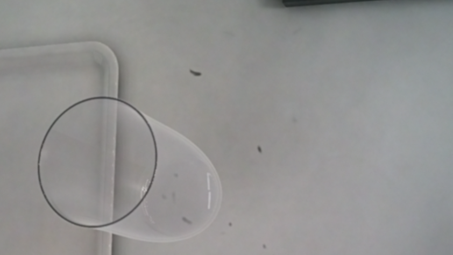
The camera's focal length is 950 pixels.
(1) To pick up the clear container near (114, 159), how wide is it across? [millimeters]
Solution: 85 mm wide.
(2) Checking: how far is the clear container near (114, 159) from my camera right now? [millimeters]
Solution: 717 mm, roughly.
